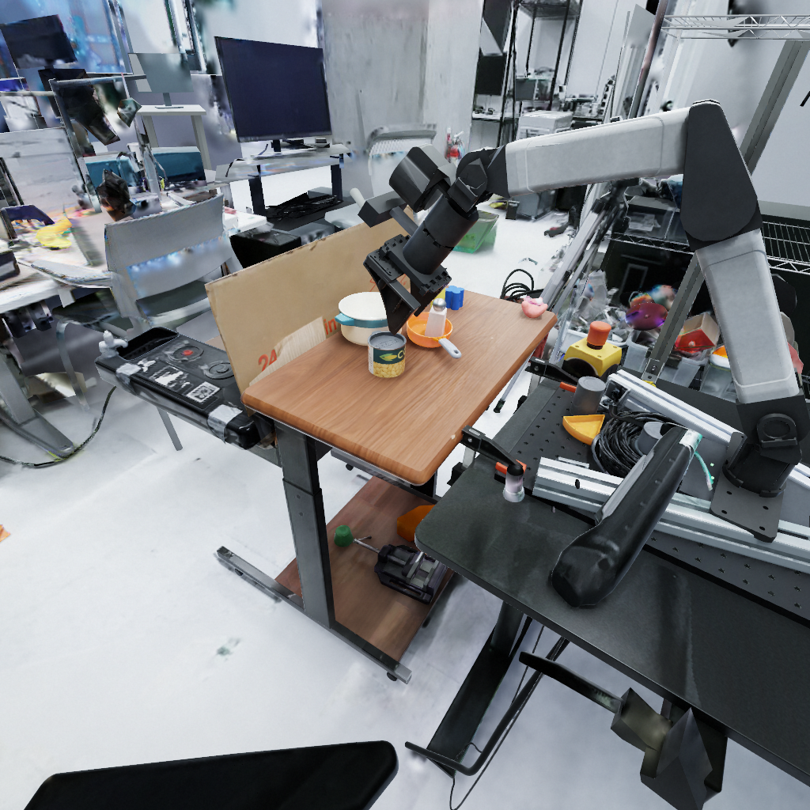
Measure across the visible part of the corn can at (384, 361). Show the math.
Physical span ~ 6.2 cm
Opposite edges: (368, 361), (404, 361)
Apparent span = 404 - 368 = 36 px
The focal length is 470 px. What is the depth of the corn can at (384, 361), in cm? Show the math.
Distance from the camera = focal length * physical span / apparent span = 470 * 6.2 / 36 = 80.9 cm
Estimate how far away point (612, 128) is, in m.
0.480
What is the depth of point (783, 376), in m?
0.515
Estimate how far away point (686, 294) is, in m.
0.827
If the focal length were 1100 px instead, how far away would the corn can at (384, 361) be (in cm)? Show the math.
Distance from the camera = focal length * physical span / apparent span = 1100 * 6.2 / 36 = 189.4 cm
